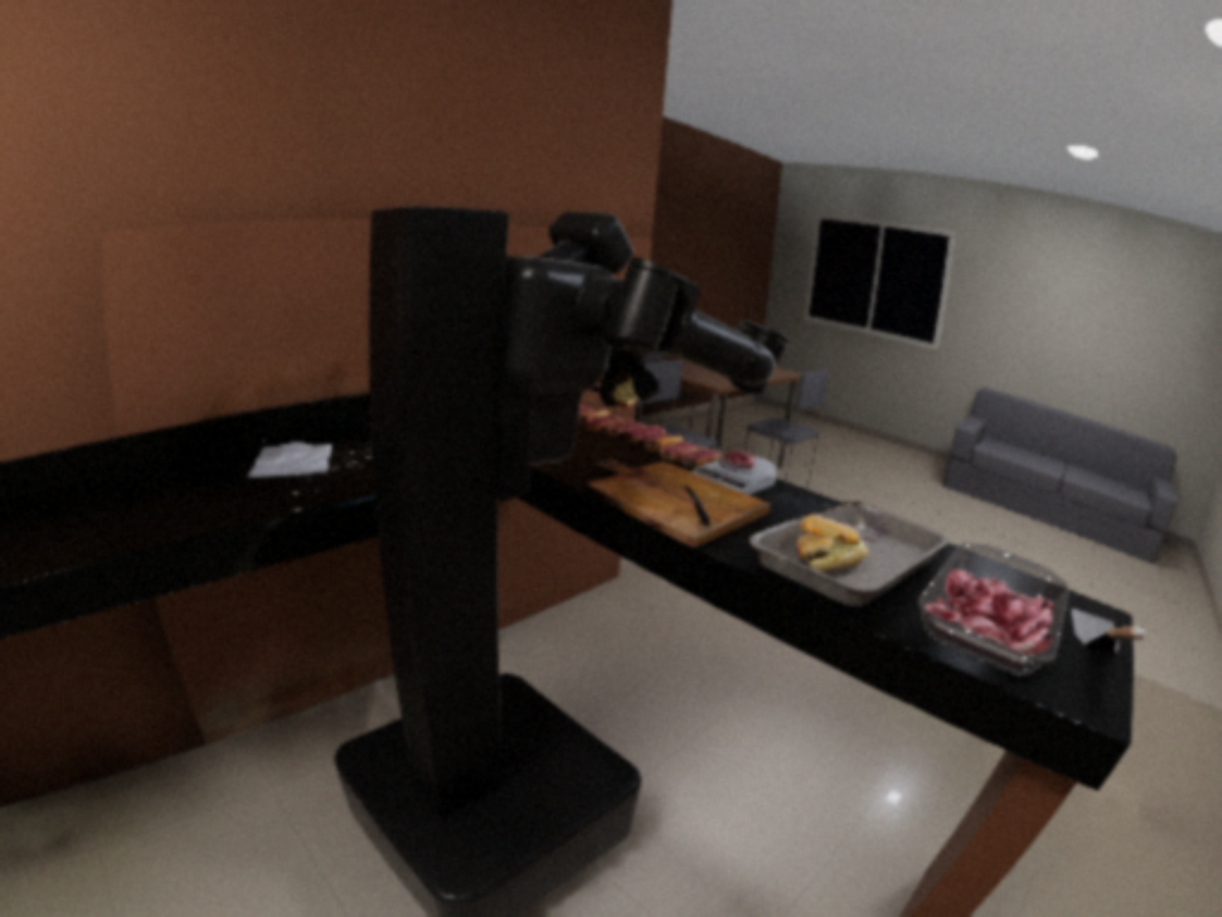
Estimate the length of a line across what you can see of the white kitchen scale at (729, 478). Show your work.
Actual size ≈ 20.4 cm
Opposite edges: (696, 475), (775, 475)
Size in pixels = 775 - 696 = 79 px
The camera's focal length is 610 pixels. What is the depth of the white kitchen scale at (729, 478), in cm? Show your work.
Distance from the camera = focal length * actual size / size in pixels = 610 * 20.4 / 79 = 157.5 cm
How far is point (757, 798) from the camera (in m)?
1.661
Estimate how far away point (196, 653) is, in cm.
147.2
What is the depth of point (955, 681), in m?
0.825
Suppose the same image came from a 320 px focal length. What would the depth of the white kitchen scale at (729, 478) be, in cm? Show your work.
Distance from the camera = focal length * actual size / size in pixels = 320 * 20.4 / 79 = 82.6 cm
